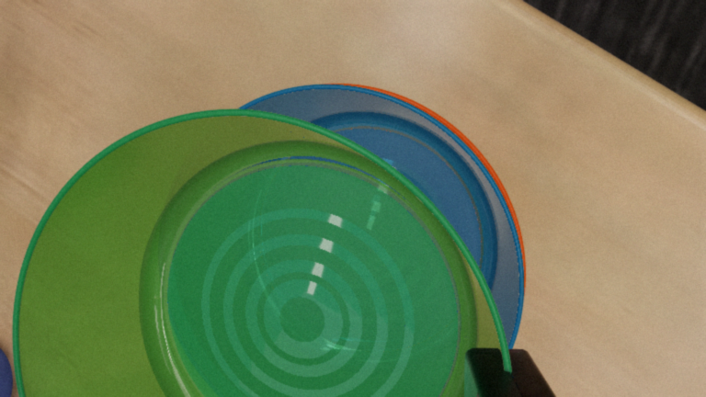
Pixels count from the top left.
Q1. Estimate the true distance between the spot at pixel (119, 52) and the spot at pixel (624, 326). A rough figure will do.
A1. 22 cm.

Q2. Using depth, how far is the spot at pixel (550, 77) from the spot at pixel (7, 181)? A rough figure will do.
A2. 23 cm.

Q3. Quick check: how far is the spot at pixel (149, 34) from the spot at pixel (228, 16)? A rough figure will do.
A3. 4 cm.

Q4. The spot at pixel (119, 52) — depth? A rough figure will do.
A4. 30 cm.

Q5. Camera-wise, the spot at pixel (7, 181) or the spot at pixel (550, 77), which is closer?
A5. The spot at pixel (550, 77).

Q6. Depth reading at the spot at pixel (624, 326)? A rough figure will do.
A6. 26 cm.

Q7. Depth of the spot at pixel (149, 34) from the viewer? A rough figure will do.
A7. 29 cm.

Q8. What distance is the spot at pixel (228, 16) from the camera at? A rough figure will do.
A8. 28 cm.

